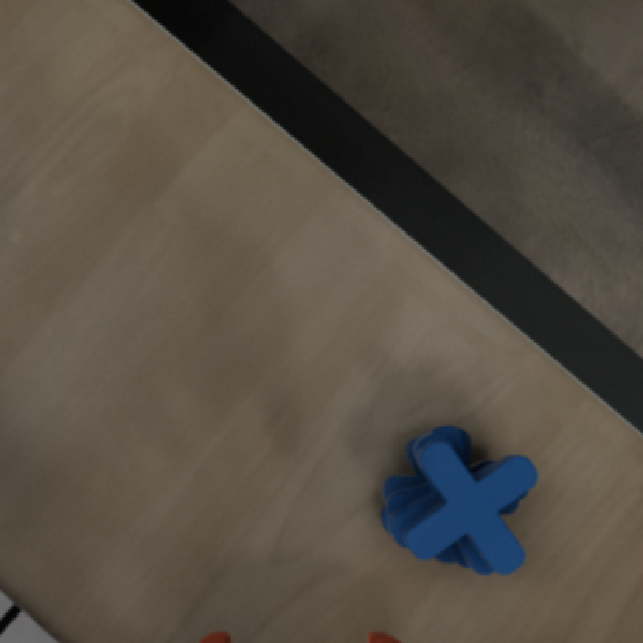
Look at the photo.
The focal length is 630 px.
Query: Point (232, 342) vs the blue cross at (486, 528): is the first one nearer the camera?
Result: No.
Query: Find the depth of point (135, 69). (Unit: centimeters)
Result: Estimated at 26.4 cm.
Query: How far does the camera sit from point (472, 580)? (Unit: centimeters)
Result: Maybe 23.2 cm.
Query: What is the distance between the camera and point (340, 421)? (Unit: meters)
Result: It's 0.241 m away.
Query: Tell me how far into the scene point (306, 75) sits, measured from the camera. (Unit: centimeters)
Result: Approximately 106.6 cm.
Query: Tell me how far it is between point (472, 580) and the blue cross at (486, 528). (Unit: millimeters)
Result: Roughly 52 mm.
